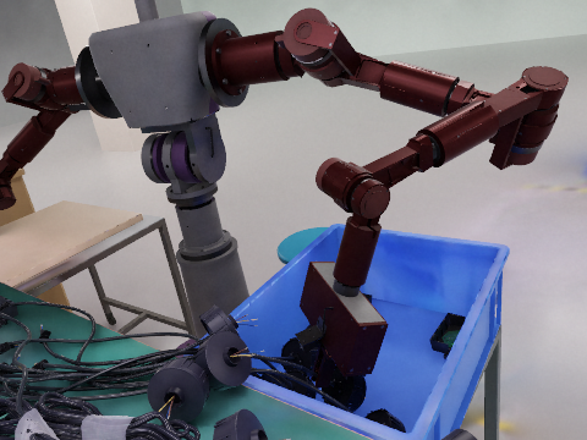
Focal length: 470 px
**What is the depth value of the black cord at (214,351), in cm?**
58.7 centimetres

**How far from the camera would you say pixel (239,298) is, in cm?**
121.6 centimetres

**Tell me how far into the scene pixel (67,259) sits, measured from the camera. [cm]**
149.5 centimetres

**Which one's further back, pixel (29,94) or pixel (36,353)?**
Pixel (29,94)

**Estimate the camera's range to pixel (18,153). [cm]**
129.3 centimetres

